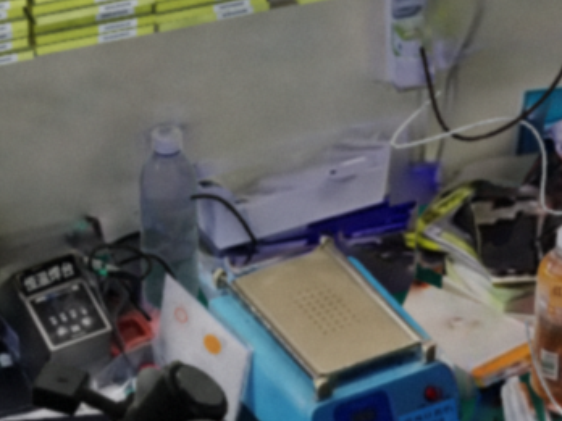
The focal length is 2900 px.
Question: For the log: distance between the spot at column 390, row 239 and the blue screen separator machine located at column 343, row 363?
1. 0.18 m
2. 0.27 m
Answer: 2

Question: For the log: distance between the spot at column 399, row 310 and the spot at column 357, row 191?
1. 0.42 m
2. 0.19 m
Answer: 2

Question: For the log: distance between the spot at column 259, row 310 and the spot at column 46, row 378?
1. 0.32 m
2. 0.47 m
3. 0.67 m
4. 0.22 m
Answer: 2

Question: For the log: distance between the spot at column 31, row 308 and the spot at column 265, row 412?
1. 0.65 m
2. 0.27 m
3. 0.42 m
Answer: 2

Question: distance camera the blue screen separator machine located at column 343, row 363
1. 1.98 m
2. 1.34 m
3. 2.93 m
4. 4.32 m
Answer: 3

